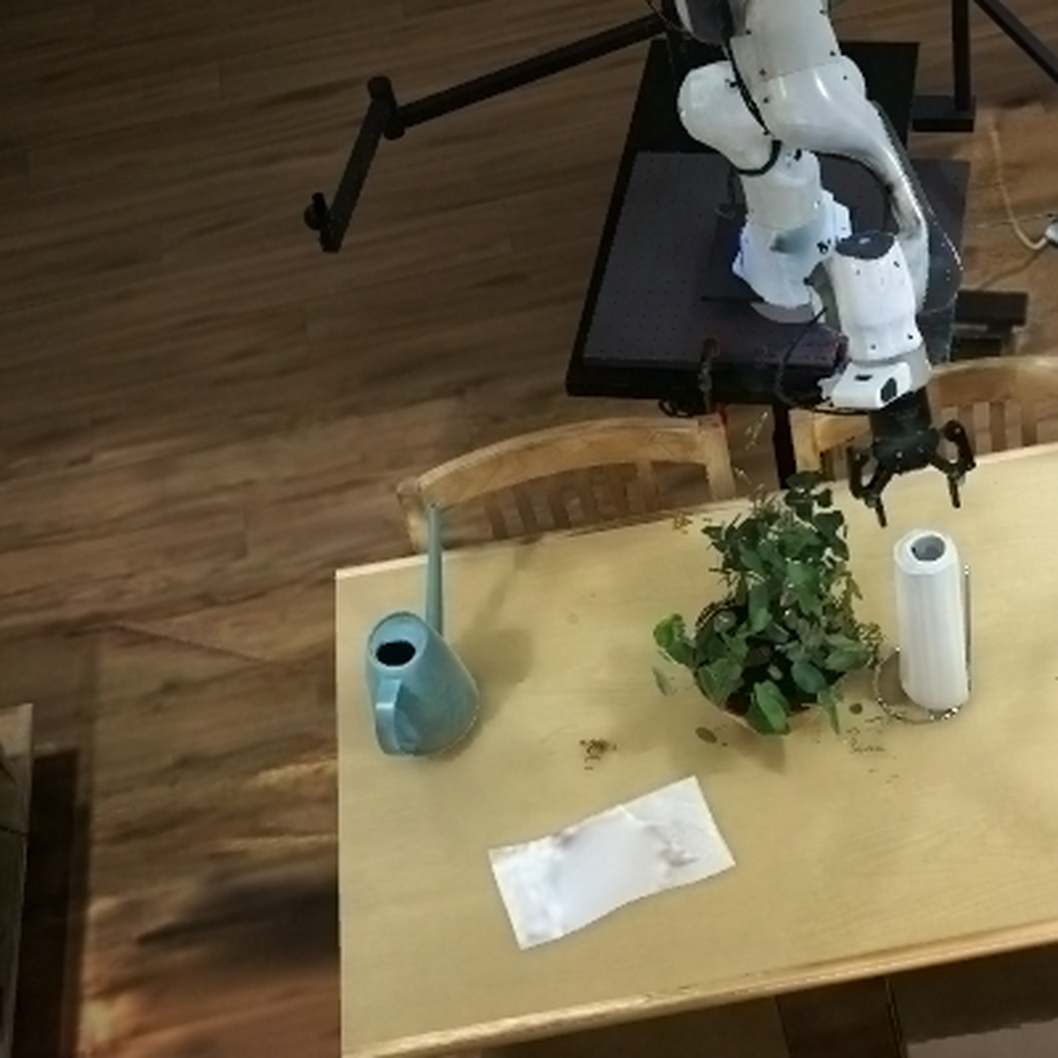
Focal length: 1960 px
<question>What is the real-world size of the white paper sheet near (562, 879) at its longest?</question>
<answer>My estimate is 0.28 meters.</answer>
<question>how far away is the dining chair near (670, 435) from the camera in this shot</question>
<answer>It's 2.76 meters away.</answer>
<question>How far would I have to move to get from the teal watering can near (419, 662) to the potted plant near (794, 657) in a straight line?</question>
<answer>0.48 meters or so.</answer>
